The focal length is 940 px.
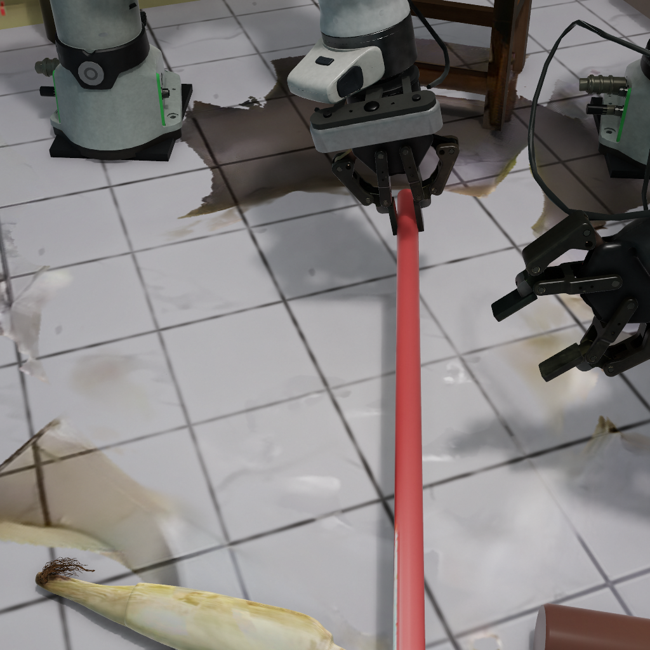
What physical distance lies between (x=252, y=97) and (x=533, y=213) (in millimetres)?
484

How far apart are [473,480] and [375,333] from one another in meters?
0.222

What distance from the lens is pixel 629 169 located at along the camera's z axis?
1.264 m

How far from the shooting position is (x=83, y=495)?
0.882 metres

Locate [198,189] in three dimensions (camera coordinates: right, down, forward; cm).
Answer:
(-16.8, -18.1, 125.2)

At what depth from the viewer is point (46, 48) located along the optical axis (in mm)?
1551

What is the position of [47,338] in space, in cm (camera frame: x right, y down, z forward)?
(-30.7, 1.5, 103.9)

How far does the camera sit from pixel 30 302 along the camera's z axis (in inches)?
42.68

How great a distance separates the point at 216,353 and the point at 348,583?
12.46 inches

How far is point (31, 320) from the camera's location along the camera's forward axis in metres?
1.062

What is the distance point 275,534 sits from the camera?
0.850 metres

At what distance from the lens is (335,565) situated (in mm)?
826

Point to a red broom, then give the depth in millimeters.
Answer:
(412, 499), 758 millimeters

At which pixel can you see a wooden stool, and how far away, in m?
(513,19), 1.255 m

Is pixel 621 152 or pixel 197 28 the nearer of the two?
pixel 621 152

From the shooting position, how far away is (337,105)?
2.925 ft

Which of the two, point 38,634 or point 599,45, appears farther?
point 599,45

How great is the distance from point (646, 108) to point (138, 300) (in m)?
0.698

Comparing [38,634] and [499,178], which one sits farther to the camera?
[499,178]
